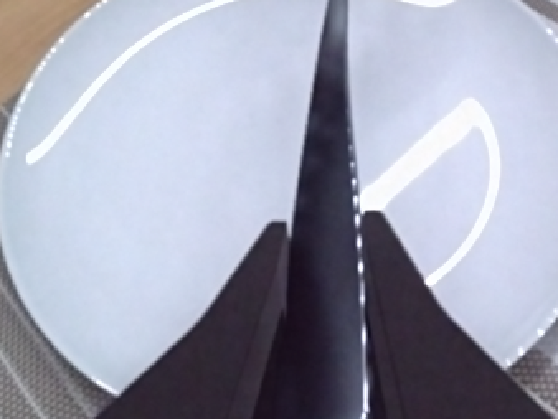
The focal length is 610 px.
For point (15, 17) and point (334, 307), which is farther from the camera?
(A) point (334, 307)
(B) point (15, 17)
B

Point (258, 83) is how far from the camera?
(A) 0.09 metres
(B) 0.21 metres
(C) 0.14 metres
B

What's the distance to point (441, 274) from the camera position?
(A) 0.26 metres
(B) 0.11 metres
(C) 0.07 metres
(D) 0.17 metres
D

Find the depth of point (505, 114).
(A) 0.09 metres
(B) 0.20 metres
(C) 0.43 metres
B

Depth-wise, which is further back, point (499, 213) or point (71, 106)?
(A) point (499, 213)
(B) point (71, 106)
B

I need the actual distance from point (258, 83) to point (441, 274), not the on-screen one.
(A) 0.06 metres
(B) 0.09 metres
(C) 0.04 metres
B

